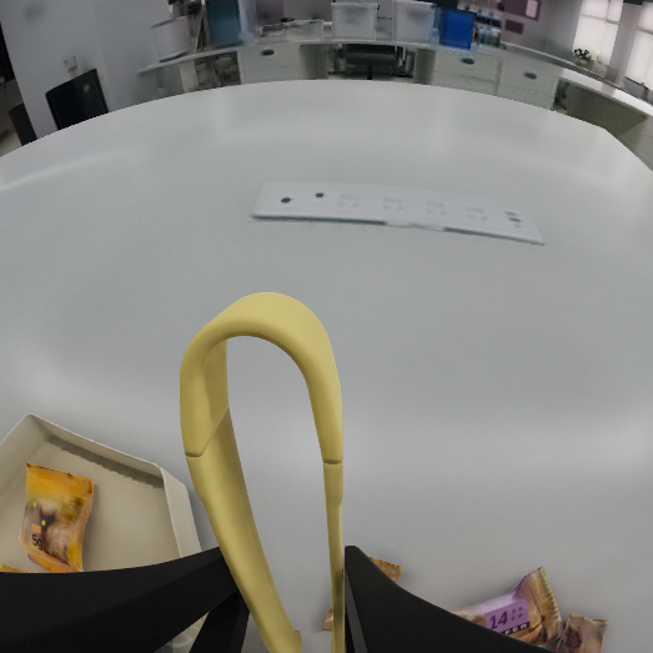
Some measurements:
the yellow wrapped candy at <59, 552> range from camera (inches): 4.5
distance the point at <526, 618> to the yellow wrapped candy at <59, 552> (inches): 9.4
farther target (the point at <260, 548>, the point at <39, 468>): point at <39, 468>
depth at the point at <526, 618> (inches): 3.9
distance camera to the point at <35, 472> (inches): 5.7
